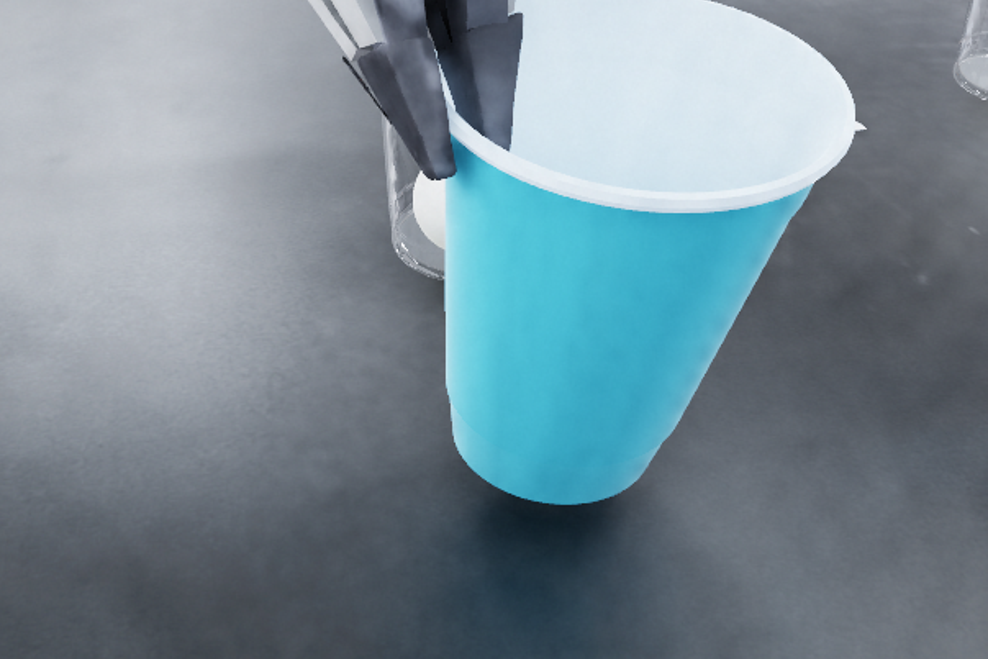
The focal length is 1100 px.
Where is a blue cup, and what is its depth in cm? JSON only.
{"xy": [621, 335], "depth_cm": 24.2}
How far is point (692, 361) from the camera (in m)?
0.26
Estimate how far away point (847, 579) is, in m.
0.30
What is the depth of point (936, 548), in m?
0.31
